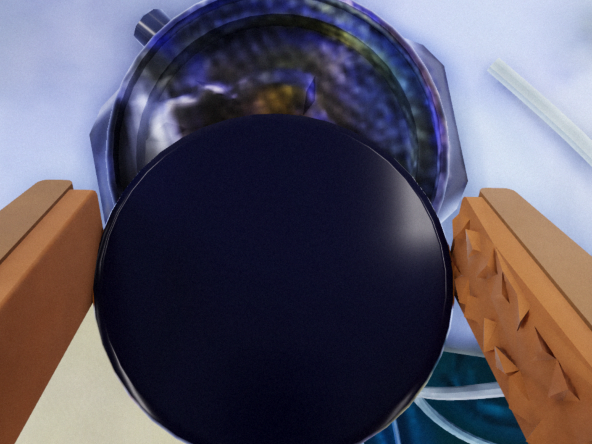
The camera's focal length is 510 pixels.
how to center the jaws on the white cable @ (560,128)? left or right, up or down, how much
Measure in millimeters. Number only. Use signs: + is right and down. +44, -8
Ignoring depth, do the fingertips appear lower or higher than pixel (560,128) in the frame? lower
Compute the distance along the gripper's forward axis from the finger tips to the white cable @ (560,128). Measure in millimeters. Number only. 20
